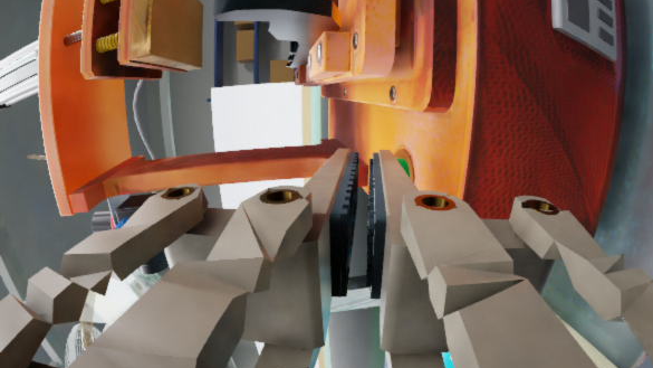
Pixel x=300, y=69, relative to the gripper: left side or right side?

left

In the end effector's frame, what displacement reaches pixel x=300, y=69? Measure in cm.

5.3 to the left; 5.0 up; 13.5 forward

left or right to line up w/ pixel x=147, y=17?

left

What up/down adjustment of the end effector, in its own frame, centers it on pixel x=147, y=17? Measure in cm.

8.7 up

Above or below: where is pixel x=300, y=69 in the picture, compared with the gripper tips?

above

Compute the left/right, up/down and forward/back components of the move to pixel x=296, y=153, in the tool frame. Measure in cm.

5.5 to the left; 1.6 down; 11.7 forward

